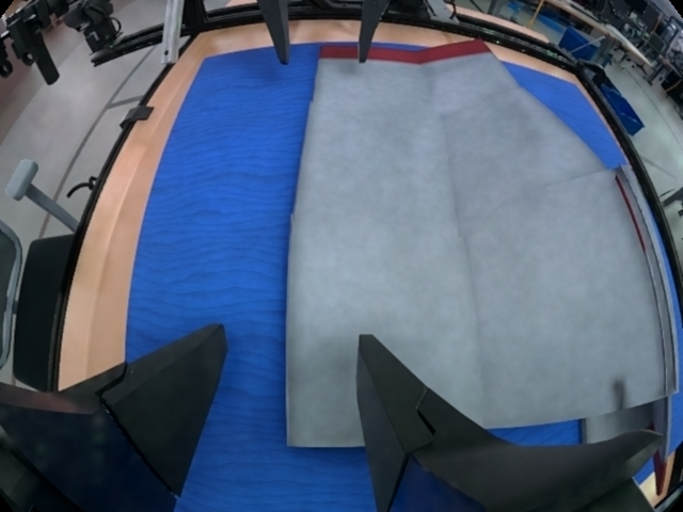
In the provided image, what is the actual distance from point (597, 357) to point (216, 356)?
12.8cm

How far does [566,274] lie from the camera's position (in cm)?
8.3

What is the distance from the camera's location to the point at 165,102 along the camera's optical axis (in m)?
0.277

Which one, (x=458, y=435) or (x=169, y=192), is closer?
(x=458, y=435)

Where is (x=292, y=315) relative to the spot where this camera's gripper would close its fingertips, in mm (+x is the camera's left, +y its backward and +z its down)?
(1, -15, -7)

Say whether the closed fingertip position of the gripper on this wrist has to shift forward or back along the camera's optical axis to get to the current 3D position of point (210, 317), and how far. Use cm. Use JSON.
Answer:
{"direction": "forward", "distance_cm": 2.2}

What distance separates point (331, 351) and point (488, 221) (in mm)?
81

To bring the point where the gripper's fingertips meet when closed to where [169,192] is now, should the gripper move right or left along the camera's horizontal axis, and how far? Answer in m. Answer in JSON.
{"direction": "left", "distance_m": 0.075}

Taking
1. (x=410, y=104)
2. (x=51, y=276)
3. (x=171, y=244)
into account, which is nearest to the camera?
(x=171, y=244)

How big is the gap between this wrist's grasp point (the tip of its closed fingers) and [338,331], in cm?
2.0

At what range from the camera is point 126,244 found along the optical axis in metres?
0.208

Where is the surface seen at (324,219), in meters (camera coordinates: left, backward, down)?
(0.007, -0.116, -0.015)

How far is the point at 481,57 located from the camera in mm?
150

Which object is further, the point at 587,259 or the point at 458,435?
the point at 587,259

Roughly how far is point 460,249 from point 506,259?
0.020 metres

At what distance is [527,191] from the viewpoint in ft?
0.335

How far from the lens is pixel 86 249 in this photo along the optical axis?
205mm

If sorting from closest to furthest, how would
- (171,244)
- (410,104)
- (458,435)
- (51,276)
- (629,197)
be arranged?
(458,435) → (629,197) → (171,244) → (410,104) → (51,276)

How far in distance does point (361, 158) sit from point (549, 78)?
0.794ft

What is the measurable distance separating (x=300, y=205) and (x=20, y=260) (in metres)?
1.107

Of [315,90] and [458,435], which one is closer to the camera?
[458,435]

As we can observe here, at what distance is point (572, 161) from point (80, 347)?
0.367 m

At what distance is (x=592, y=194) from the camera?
80 millimetres

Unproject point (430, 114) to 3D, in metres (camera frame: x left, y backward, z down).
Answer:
(-0.052, -0.148, -0.082)

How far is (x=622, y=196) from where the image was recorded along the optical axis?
7.1 centimetres

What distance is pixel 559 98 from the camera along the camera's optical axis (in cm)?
17.9

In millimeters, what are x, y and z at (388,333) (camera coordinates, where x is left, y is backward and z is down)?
(-17, -100, 28)
